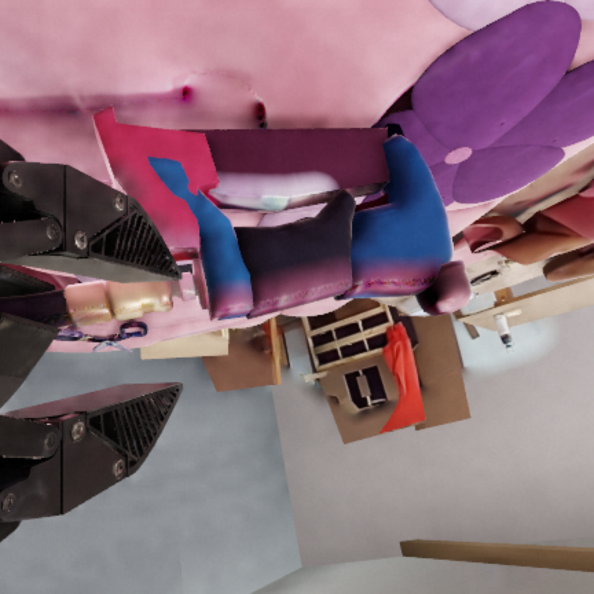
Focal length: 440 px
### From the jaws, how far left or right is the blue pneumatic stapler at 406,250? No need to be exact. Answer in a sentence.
The left-right offset of the blue pneumatic stapler at 406,250 with respect to the end effector is 12 cm right.

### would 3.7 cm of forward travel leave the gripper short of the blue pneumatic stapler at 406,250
Yes

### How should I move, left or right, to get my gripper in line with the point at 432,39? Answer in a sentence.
Relative to the end effector, the point at 432,39 falls on the right.

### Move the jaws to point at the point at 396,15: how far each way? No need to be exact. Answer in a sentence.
To point right at the point at 396,15, I need to shift 11 cm right and 17 cm up.

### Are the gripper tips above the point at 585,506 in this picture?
Yes.

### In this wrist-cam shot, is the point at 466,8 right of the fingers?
Yes

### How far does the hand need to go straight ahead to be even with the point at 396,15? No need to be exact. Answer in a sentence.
Depth-wise, along the approach, the point at 396,15 lies in front of the fingers by 4 cm.

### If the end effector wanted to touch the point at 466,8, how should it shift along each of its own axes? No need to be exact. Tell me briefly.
Go 15 cm right, 17 cm up and 4 cm forward.

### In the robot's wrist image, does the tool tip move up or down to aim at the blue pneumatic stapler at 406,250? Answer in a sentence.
Aiming the end effector at the blue pneumatic stapler at 406,250 requires, in the camera image, a move up.

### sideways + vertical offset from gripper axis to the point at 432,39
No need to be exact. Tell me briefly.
Go 13 cm right and 17 cm up.

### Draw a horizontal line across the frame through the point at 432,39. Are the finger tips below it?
Yes.

